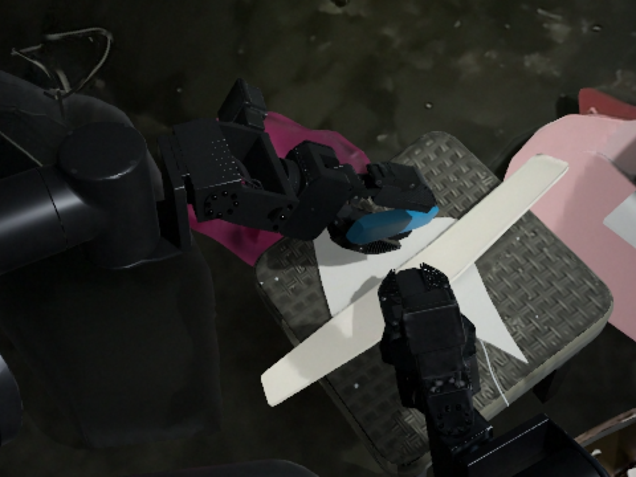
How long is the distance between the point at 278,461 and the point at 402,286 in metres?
0.692

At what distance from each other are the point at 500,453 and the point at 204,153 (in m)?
0.358

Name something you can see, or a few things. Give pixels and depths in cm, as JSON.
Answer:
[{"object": "blue utility knife", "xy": [410, 220], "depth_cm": 94.2}, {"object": "white foam bar", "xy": [490, 221], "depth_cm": 104.2}]

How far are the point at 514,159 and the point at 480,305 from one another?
1.759 ft

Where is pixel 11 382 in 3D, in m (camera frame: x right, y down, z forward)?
(-0.144, 0.067, 0.432)

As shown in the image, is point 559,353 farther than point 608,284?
No

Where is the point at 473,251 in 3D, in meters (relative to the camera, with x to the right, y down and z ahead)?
(0.174, 0.014, 1.032)

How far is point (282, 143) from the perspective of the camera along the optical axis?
1546 mm

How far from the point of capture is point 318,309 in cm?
104.9

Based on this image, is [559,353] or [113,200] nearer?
[113,200]

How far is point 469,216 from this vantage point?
3.437ft

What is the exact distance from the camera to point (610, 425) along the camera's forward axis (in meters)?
0.976

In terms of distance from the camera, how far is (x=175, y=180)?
2.589ft

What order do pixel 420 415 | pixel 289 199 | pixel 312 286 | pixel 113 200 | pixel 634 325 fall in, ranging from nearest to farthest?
1. pixel 113 200
2. pixel 289 199
3. pixel 420 415
4. pixel 312 286
5. pixel 634 325

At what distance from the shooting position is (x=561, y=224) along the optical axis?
4.753 ft

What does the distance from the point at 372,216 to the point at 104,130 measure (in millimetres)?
268

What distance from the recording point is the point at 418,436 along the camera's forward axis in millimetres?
983

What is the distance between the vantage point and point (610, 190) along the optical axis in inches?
57.52
